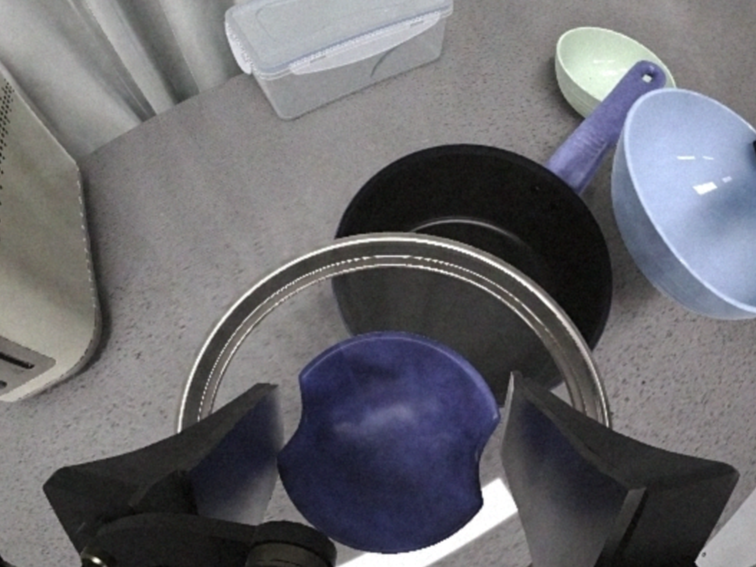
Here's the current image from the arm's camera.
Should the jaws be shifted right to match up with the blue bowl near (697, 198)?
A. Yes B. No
A
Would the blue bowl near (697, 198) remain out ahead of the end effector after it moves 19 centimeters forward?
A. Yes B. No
B
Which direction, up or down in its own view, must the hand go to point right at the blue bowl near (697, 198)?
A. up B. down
A
